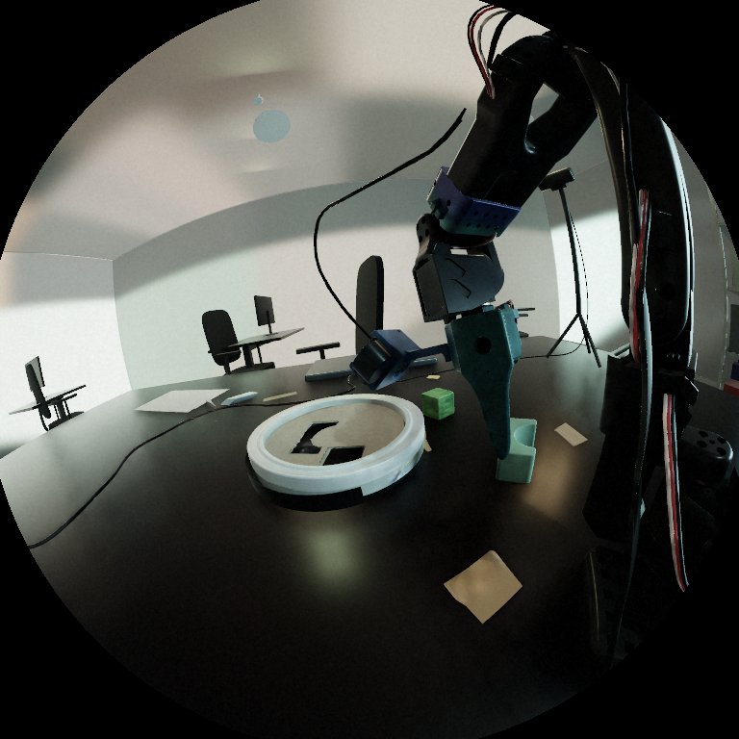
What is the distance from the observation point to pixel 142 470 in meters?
0.23

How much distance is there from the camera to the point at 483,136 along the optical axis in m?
0.08

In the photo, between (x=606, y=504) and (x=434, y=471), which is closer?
(x=606, y=504)

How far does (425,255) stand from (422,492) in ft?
0.56

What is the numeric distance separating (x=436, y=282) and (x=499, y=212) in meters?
0.06

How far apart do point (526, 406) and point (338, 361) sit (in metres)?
0.46

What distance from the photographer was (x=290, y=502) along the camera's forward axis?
0.18m

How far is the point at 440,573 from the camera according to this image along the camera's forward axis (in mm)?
113

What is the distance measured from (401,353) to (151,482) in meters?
0.30

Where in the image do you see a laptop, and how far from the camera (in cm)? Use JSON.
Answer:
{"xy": [328, 366], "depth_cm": 61.7}

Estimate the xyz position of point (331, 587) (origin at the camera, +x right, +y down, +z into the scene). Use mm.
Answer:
(-21, 121, 112)

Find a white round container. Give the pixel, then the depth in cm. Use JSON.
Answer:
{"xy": [364, 438], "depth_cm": 24.5}

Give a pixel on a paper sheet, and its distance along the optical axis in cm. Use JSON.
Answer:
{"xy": [166, 401], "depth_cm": 53.7}

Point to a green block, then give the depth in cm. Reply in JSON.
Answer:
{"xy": [444, 407], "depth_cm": 30.4}

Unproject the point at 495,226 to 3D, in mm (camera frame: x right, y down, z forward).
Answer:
(80, -91, 139)

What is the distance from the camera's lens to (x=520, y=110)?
60 millimetres

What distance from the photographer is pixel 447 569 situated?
0.12 meters

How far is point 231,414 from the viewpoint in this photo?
41.4 cm

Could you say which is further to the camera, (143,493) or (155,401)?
(155,401)

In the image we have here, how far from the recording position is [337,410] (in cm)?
31.2

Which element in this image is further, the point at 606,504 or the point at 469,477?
the point at 469,477
